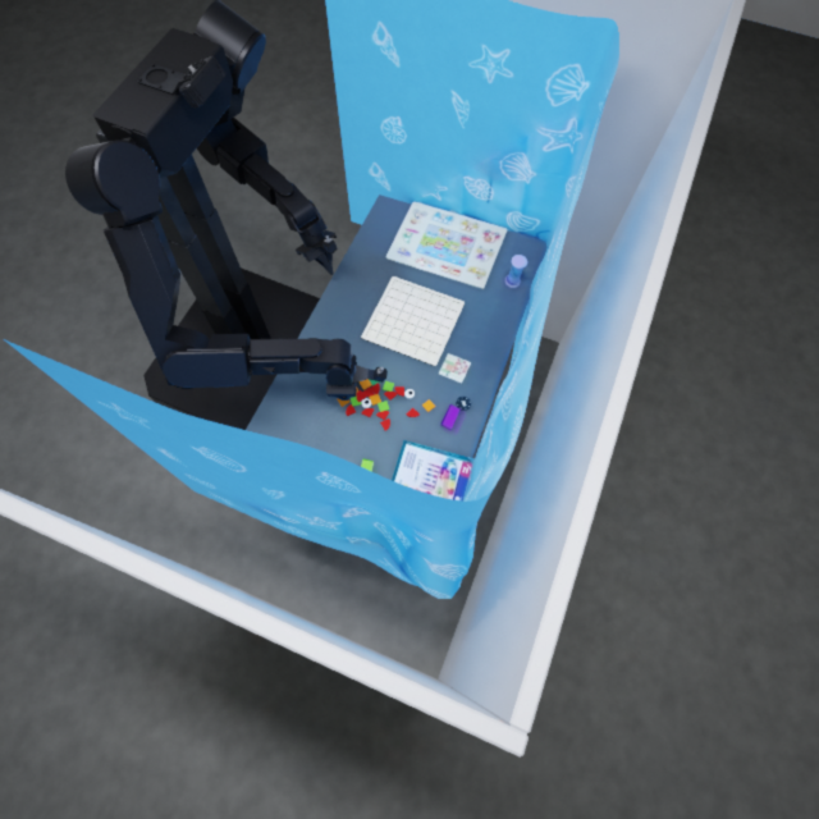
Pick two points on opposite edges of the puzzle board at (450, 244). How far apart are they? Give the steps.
Actual span ≈ 29.6 cm
Edges: (399, 228), (495, 259)
Apparent span = √((495 - 399)² + (259 - 228)²) = 101 px
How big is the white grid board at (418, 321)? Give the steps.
Actual span ≈ 22.0 cm
Edges: (376, 306), (450, 334)
Apparent span = √((450 - 376)² + (334 - 306)²) = 79 px
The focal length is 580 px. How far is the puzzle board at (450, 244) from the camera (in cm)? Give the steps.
Depth = focal length × actual span / apparent span = 580 × 29.6 / 101 = 170.0 cm
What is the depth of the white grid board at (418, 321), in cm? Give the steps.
Depth = focal length × actual span / apparent span = 580 × 22.0 / 79 = 161.5 cm
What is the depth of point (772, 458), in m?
2.236
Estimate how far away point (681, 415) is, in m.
2.302
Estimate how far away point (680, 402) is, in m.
2.324
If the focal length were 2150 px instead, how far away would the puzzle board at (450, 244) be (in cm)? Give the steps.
Depth = focal length × actual span / apparent span = 2150 × 29.6 / 101 = 630.1 cm
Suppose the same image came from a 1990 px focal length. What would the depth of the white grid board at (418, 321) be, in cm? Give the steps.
Depth = focal length × actual span / apparent span = 1990 × 22.0 / 79 = 554.2 cm
